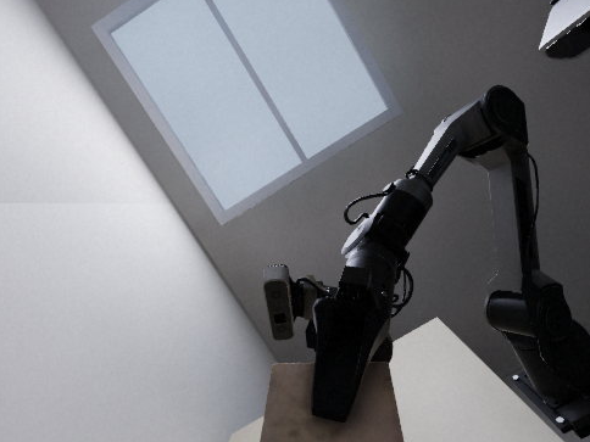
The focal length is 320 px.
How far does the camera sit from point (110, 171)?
1.239 m

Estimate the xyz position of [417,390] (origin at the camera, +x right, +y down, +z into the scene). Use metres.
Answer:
(0.268, 0.363, 0.623)

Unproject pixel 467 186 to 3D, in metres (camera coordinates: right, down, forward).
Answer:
(0.830, -0.153, 1.439)

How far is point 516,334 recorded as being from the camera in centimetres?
42.2

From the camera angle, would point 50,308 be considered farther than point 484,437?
Yes

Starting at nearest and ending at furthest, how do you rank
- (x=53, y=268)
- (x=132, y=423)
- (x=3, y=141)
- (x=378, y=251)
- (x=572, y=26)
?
1. (x=572, y=26)
2. (x=378, y=251)
3. (x=132, y=423)
4. (x=53, y=268)
5. (x=3, y=141)

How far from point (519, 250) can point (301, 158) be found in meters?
1.166

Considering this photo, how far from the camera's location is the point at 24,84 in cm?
110.9

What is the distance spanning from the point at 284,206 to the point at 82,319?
940 mm

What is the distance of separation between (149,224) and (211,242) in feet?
1.198

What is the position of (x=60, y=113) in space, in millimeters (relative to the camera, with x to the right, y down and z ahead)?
(-755, -342, 1182)

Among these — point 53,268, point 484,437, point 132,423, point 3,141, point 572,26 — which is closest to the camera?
point 572,26

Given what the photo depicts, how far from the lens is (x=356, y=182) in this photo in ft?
4.889

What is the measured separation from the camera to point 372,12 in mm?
1452

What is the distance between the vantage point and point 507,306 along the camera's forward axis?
418mm

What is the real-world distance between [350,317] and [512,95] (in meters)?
0.390

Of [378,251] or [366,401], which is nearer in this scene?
[366,401]

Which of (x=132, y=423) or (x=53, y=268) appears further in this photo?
(x=53, y=268)

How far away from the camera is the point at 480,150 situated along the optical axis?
0.462m

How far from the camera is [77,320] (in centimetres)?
73.2

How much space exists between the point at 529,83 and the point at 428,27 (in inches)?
20.58

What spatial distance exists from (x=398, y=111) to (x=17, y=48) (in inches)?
54.45

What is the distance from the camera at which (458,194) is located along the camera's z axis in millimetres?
1444
